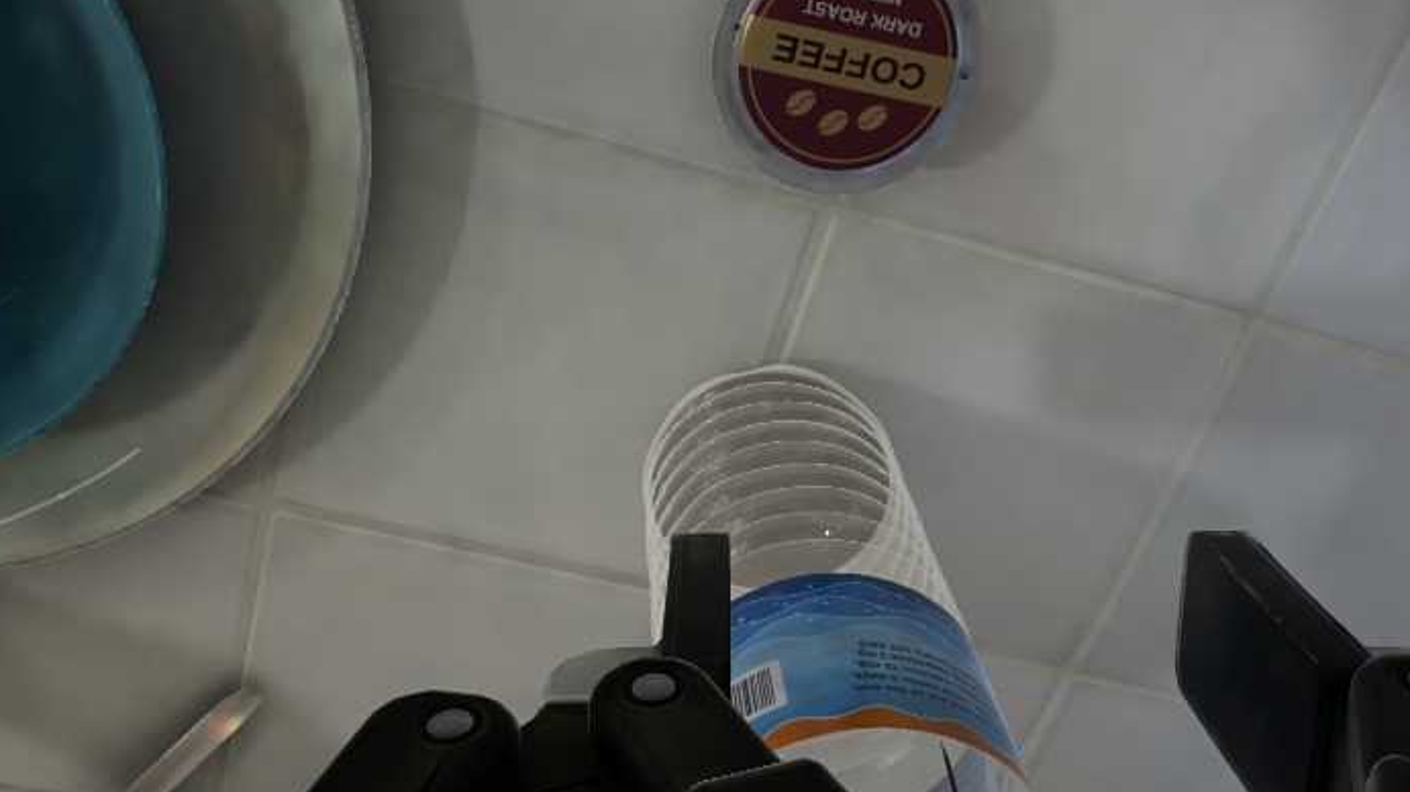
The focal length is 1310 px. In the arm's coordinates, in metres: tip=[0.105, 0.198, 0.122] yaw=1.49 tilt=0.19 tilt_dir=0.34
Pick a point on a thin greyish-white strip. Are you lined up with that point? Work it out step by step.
Thin greyish-white strip: pixel (200, 748)
Where the gripper would land: (791, 217)
Offset right in the picture ≈ -0.159 m
Offset up in the picture ≈ -0.140 m
Picture right, in the arm's axes = (cos(yaw), sin(yaw)) = (cos(1.49), sin(1.49)) = (0.081, 0.997)
Picture up, in the arm's axes = (-sin(yaw), cos(yaw)) = (-0.997, 0.081)
Move = offset right × picture right + offset up × picture up = -0.159 × (0.081, 0.997) + (-0.140) × (-0.997, 0.081) = (0.127, -0.170) m
Goal = tip + move = (0.105, 0.198) + (0.127, -0.170) = (0.232, 0.028) m
Distance to move = √(0.127² + (-0.170)²) = 0.212 m
Lined up (within 0.02 m)? 0.212 ≥ 0.02, so no
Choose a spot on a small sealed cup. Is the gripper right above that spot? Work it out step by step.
Small sealed cup: pixel (835, 45)
Where the gripper would land: (791, 217)
Offset right in the picture ≈ 0.001 m
Offset up in the picture ≈ 0.048 m
Picture right, in the arm's axes = (cos(yaw), sin(yaw)) = (cos(1.49), sin(1.49)) = (0.081, 0.997)
Picture up, in the arm's axes = (-sin(yaw), cos(yaw)) = (-0.997, 0.081)
Move = offset right × picture right + offset up × picture up = 0.001 × (0.081, 0.997) + 0.048 × (-0.997, 0.081) = (-0.048, 0.005) m
Goal = tip + move = (0.105, 0.198) + (-0.048, 0.005) = (0.057, 0.203) m
Distance to move = √((-0.048)² + 0.005²) = 0.048 m
Lined up (within 0.02 m)? 0.048 ≥ 0.02, so no
